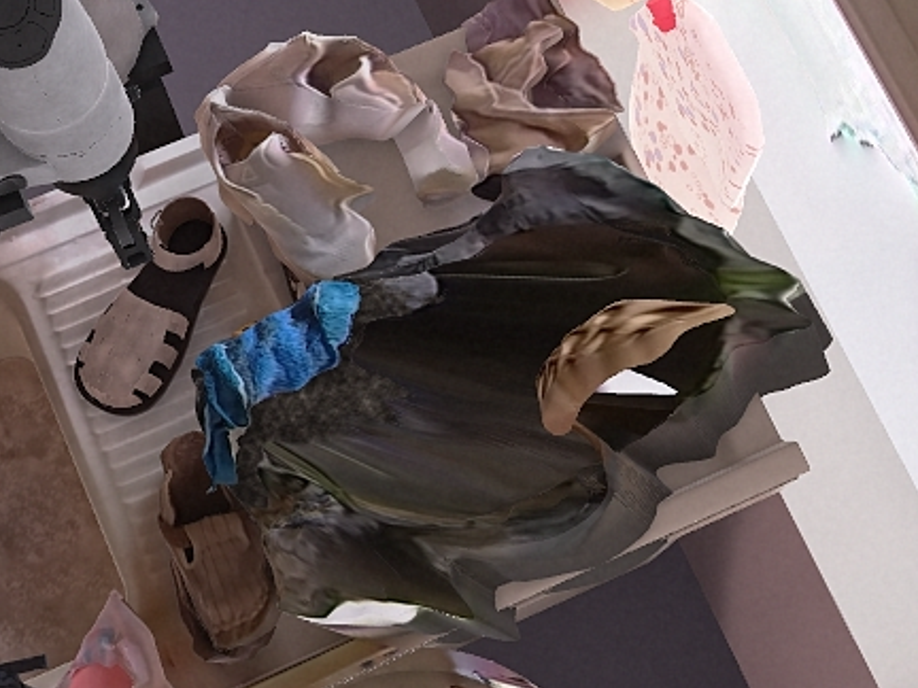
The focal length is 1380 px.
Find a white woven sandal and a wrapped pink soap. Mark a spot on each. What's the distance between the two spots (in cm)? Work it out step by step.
White woven sandal: pixel (192, 245), depth ≈ 146.3 cm
Wrapped pink soap: pixel (105, 667), depth ≈ 132.4 cm
Offset in the image plane ≈ 42.8 cm
Depth offset = 146.3 - 132.4 = 13.9 cm
Straight-line distance = sqrt(offset in the image plane^2 + depth offset^2) = sqrt(42.8^2 + 13.9^2) = 45.0 cm
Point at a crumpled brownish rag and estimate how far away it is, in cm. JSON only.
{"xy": [500, 136], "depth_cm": 145.6}
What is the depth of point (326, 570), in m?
1.22
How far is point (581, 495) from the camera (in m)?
1.26
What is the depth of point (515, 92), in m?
1.47
